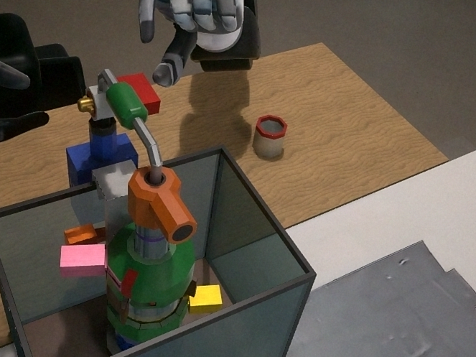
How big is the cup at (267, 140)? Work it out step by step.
True span ≈ 5.0 cm
Opposite edges: (264, 155), (274, 115)
Span in the image = √((274 - 264)² + (155 - 115)²) = 41 px
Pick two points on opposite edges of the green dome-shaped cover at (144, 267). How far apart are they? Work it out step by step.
True span ≈ 6.3 cm
Opposite edges: (107, 256), (190, 281)
Span in the image = √((190 - 107)² + (281 - 256)²) = 87 px
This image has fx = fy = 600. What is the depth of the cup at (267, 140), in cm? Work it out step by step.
Distance = focal length × true span / span in the image = 600 × 5.0 / 41 = 73.2 cm
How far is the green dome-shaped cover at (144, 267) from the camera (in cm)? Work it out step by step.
Distance = focal length × true span / span in the image = 600 × 6.3 / 87 = 43.4 cm
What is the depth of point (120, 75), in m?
2.00
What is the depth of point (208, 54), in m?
0.64
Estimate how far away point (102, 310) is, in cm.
54.7
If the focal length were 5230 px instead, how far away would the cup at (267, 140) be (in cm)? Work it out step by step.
Distance = focal length × true span / span in the image = 5230 × 5.0 / 41 = 637.8 cm
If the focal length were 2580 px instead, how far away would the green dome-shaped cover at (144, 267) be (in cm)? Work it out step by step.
Distance = focal length × true span / span in the image = 2580 × 6.3 / 87 = 186.8 cm
